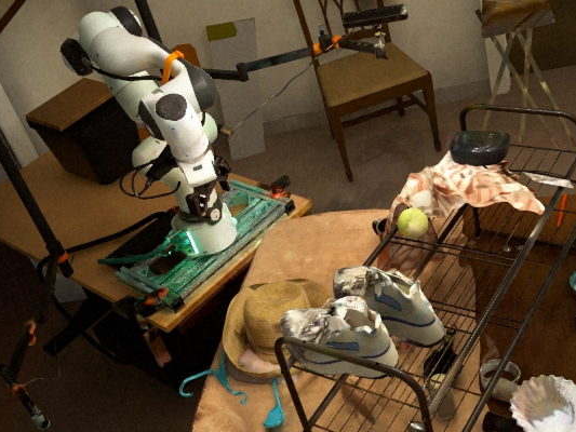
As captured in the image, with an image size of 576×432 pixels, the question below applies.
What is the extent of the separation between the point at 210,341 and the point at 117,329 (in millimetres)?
398

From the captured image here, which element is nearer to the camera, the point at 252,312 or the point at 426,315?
the point at 426,315

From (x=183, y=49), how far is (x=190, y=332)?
4.309 ft

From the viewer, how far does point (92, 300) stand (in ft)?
11.38

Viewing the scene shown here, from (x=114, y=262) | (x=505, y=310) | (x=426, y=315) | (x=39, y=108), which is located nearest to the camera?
(x=426, y=315)

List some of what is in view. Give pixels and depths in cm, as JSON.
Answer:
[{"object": "chair", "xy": [360, 72], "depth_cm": 376.2}, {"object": "shoe rack", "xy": [443, 387], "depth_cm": 136.6}, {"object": "white paper filters", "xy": [562, 403], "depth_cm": 162.0}]

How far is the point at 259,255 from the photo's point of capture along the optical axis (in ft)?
7.60

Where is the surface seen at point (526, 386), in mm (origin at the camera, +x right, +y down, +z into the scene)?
(482, 344, 1639)

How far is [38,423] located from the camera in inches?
71.80

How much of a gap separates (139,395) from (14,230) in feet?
2.59

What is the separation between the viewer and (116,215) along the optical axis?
272.7 cm

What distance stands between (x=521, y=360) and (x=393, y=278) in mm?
496

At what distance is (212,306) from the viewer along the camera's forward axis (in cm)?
233.6

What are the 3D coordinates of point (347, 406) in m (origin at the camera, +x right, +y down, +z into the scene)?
(0.131, 0.421, 1.799)

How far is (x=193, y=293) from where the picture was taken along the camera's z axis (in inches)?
90.19

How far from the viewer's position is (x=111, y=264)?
2482 millimetres

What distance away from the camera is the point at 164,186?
2791mm
